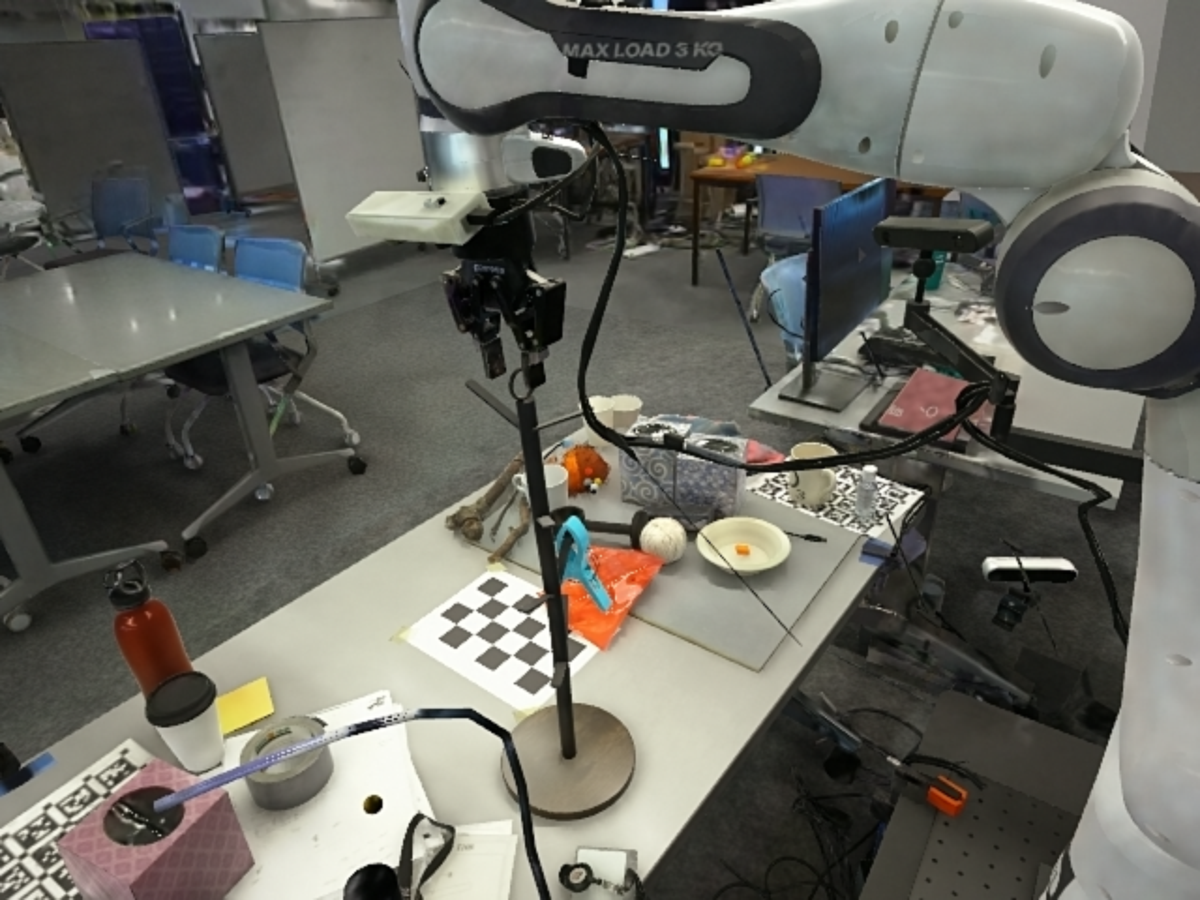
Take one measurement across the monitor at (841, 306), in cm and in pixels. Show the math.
Actual size ≈ 51.9 cm
Endpoints: (821, 410), (865, 184)
Size in pixels = √((865 − 821)² + (410 − 184)²) = 230 px
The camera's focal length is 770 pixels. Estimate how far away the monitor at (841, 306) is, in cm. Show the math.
Distance from the camera = focal length × actual size ÷ size in pixels = 770 × 51.9 ÷ 230 = 173.8 cm
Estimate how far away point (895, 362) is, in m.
2.055
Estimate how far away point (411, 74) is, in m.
0.591
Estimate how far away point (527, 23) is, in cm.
44.9
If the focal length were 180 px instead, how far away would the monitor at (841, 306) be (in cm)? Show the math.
Distance from the camera = focal length × actual size ÷ size in pixels = 180 × 51.9 ÷ 230 = 40.6 cm
